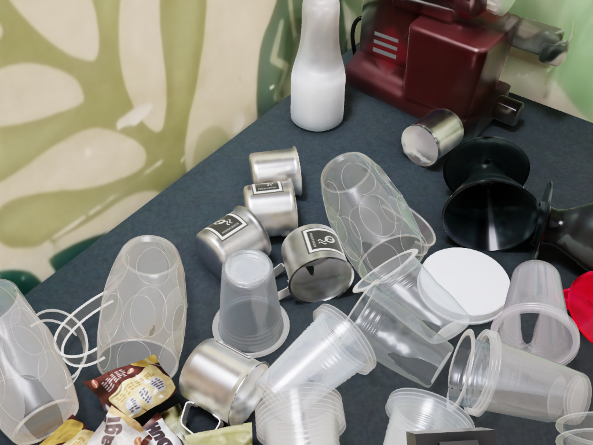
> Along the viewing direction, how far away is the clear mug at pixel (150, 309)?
21.1 inches
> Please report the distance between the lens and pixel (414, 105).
32.8 inches
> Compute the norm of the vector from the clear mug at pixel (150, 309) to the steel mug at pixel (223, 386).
3.4 inches
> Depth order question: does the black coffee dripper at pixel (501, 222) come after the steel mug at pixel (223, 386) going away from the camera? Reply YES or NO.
YES
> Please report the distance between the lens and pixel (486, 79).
30.6 inches
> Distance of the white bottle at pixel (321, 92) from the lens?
30.6 inches
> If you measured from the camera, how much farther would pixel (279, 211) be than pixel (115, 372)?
4.9 inches
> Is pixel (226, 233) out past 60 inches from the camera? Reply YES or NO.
NO
